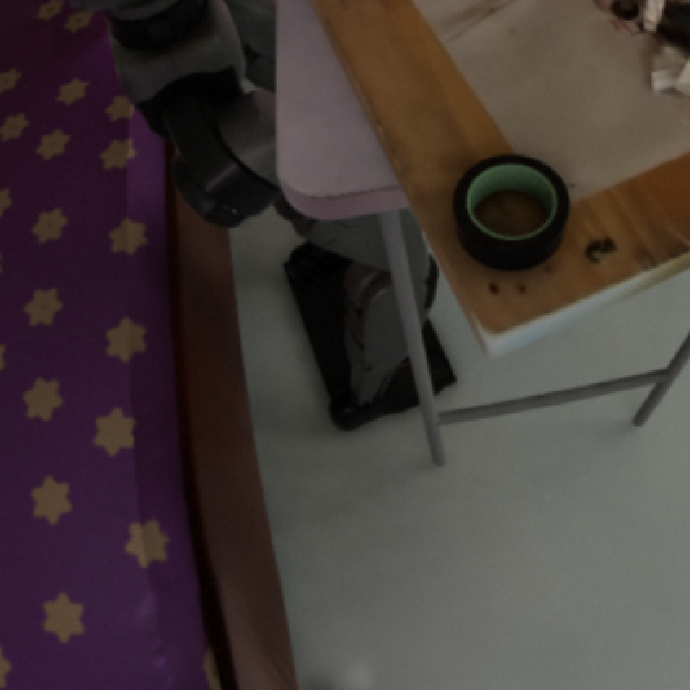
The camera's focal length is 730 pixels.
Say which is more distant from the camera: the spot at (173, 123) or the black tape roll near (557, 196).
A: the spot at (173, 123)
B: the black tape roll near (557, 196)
A
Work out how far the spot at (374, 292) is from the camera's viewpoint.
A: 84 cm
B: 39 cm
A
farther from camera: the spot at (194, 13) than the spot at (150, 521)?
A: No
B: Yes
A
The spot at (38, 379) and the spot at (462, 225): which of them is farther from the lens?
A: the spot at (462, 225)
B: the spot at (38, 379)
B
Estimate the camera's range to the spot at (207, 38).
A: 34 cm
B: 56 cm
B
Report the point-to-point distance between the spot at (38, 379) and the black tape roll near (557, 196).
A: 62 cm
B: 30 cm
A
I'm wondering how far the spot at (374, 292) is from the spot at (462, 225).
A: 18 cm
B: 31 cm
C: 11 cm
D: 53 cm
D
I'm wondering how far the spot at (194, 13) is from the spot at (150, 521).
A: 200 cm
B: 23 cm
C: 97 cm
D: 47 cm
D
